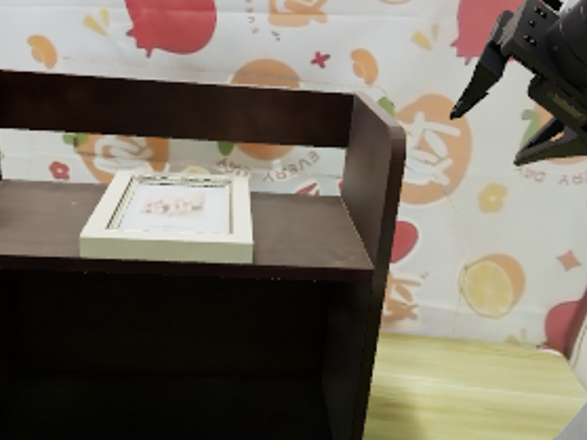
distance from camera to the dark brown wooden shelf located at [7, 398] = 71.2cm
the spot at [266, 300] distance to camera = 75.1cm
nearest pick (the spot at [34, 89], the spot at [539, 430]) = The spot at [34, 89]
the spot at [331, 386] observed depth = 72.1cm
